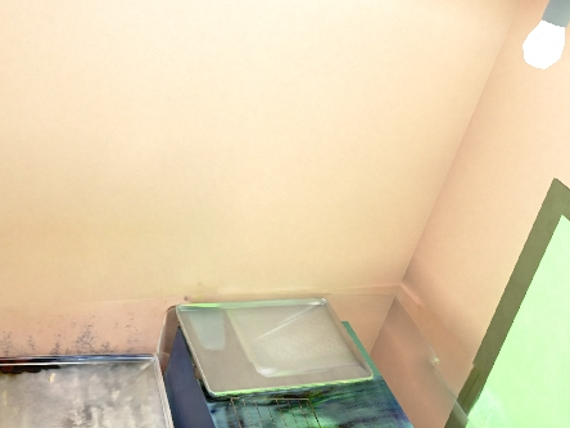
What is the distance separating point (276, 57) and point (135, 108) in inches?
18.85

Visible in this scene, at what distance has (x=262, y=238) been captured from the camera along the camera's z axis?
111.76 inches

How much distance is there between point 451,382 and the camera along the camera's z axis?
290.8 centimetres

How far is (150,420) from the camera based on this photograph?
2725mm

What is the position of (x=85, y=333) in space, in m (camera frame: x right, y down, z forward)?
(-0.743, 0.445, 2.817)

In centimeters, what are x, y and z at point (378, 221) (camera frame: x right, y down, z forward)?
(36.7, 3.1, 298.7)

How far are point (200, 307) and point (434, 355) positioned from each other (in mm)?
948

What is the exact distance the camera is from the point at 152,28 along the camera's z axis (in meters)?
2.253

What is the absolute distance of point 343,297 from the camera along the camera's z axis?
3164 mm

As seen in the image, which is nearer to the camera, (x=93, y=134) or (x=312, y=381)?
(x=93, y=134)

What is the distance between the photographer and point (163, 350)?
2999 mm

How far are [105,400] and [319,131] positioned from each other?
48.79 inches

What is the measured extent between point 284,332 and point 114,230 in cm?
75.5

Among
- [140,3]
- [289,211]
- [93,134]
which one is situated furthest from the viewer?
[289,211]

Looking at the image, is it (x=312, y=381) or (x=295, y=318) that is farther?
(x=295, y=318)

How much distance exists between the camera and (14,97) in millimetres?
2228

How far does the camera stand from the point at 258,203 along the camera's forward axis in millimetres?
2743

